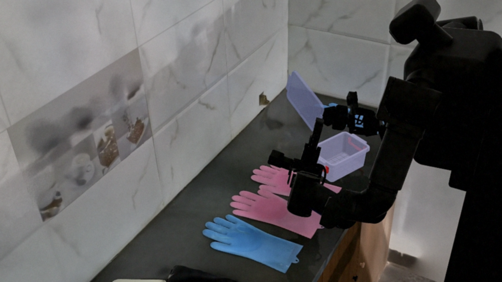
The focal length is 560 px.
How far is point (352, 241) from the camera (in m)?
2.06
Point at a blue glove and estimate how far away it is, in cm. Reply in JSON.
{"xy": [242, 242], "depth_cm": 177.4}
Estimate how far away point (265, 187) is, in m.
1.99
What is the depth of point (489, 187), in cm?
158.0
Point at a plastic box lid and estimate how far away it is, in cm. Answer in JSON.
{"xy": [310, 101], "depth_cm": 194.6}
